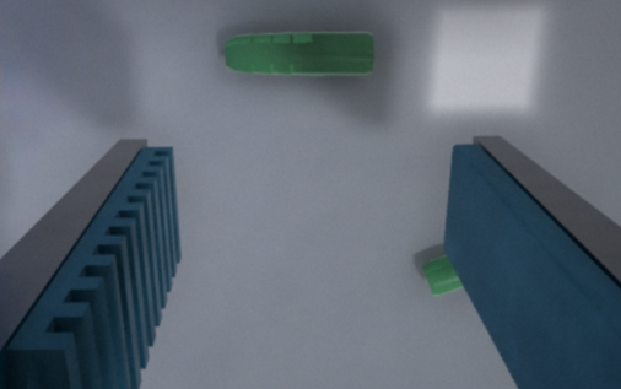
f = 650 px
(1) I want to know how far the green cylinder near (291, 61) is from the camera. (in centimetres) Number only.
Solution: 10.5
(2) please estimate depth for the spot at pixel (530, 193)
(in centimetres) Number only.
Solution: 6.8
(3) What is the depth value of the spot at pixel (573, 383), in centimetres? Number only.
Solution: 5.1
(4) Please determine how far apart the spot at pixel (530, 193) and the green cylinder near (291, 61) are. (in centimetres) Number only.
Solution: 5.0
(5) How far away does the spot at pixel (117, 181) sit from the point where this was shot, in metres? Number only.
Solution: 0.071
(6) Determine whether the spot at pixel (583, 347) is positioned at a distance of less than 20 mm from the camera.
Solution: Nope.
